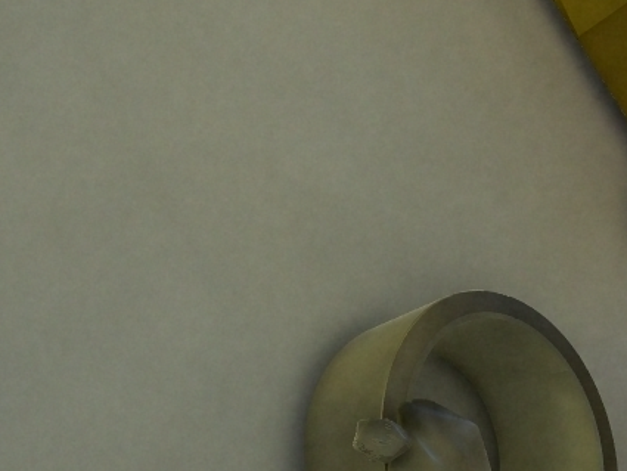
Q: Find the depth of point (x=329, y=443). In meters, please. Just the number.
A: 0.166
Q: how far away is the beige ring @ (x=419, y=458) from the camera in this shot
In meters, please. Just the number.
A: 0.143
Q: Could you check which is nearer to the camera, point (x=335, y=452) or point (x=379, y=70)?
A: point (x=335, y=452)
